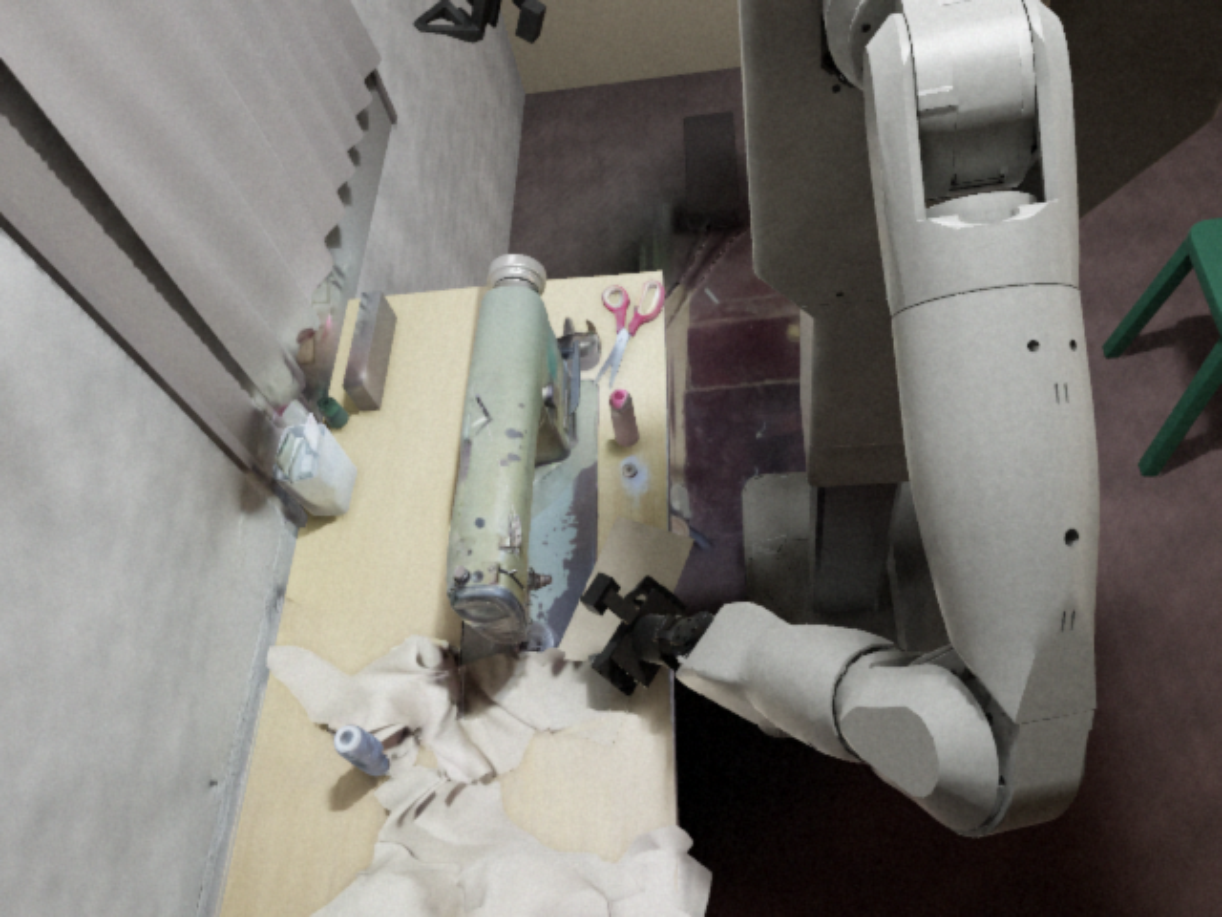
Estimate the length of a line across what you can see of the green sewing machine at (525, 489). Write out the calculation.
Real size: about 48.4 cm
Edges: (515, 655), (537, 294)
Apparent size = sqrt((537 - 515)^2 + (655 - 294)^2) = 362 px
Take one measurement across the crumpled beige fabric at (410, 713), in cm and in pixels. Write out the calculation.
Real size: about 38.6 cm
Edges: (301, 703), (584, 730)
Apparent size = sqrt((584 - 301)^2 + (730 - 703)^2) = 284 px
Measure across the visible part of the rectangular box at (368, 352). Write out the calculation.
Real size: about 20.3 cm
Edges: (359, 410), (380, 290)
Apparent size = sqrt((380 - 359)^2 + (410 - 290)^2) = 122 px
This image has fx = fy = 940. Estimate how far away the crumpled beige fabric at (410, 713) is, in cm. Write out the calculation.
Depth = focal length * real size / apparent size = 940 * 38.6 / 284 = 127.8 cm
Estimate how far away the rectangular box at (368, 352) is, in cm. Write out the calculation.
Depth = focal length * real size / apparent size = 940 * 20.3 / 122 = 156.4 cm
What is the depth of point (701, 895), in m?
1.072
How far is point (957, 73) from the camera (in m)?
0.567
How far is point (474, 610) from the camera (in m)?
1.082
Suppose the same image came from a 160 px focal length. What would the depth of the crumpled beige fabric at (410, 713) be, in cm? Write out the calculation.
Depth = focal length * real size / apparent size = 160 * 38.6 / 284 = 21.7 cm
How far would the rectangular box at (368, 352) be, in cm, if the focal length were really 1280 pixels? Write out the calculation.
Depth = focal length * real size / apparent size = 1280 * 20.3 / 122 = 213.0 cm
